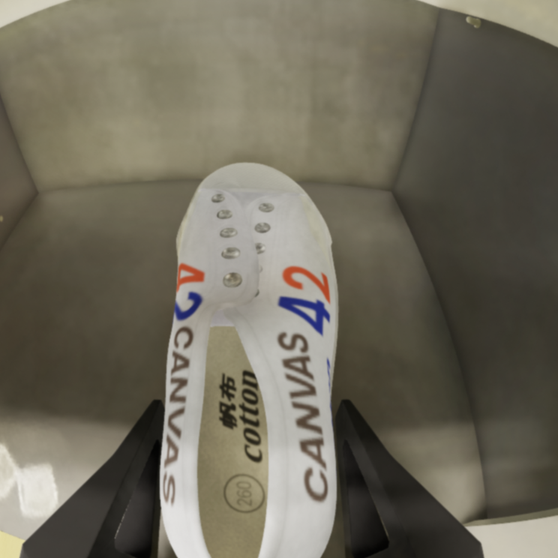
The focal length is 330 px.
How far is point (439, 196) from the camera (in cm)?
20.0
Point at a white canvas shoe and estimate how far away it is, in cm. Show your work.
Pixel: (221, 500)
Edge pixels: (165, 383), (332, 384)
Apparent span = √((332 − 165)² + (384 − 383)²) = 167 px
Physical span ≈ 6.0 cm
Distance = focal length × physical span ÷ apparent span = 330 × 6.0 ÷ 167 = 11.9 cm
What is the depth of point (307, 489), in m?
0.082
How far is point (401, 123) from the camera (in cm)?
22.4
